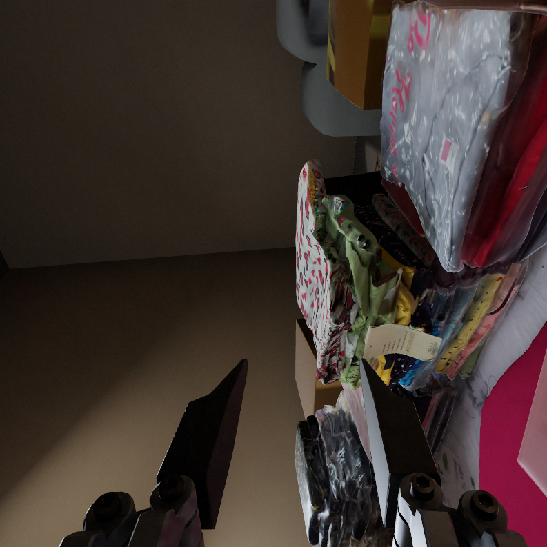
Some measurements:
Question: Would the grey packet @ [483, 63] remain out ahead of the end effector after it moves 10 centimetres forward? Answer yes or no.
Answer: Yes

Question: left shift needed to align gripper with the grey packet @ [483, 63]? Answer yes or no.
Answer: No

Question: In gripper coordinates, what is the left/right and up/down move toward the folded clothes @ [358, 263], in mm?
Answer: 60 millimetres to the right and 76 millimetres down

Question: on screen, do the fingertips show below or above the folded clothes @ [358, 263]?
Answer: Below

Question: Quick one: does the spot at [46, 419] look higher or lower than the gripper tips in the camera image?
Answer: Lower

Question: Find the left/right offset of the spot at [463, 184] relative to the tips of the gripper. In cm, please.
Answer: 14.1 centimetres to the right

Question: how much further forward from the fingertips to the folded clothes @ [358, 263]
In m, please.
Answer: Roughly 0.311 metres

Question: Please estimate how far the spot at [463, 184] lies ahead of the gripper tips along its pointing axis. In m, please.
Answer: Roughly 0.222 metres

